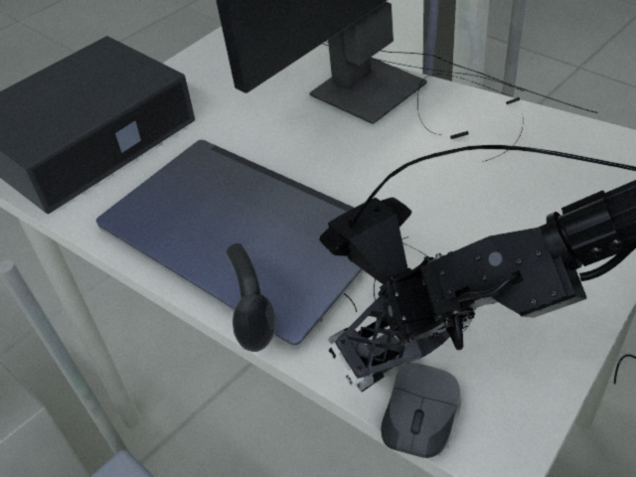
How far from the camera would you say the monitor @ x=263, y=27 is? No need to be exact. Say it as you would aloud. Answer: Ninety-two centimetres
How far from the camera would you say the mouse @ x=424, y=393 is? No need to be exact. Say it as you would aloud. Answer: Seventy-four centimetres
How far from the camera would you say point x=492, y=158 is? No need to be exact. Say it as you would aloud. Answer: One hundred five centimetres
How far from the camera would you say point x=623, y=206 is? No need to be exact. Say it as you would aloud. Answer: Fifty-one centimetres
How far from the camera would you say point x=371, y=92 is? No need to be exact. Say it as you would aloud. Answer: One hundred eighteen centimetres
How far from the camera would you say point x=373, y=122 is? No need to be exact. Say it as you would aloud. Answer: One hundred thirteen centimetres
